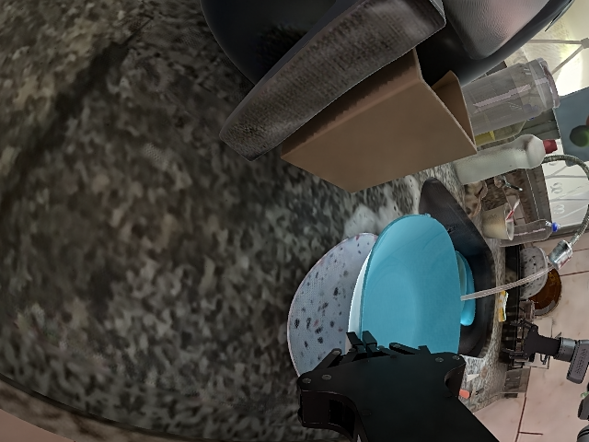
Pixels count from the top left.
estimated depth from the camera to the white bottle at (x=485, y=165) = 477 millimeters
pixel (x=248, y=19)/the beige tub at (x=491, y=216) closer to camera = pixel (x=248, y=19)
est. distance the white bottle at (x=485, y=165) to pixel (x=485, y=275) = 423 millimeters
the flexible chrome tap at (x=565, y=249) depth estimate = 332 millimeters
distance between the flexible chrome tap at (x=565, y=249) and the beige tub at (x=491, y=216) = 280 millimeters
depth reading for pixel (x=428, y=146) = 149 millimeters
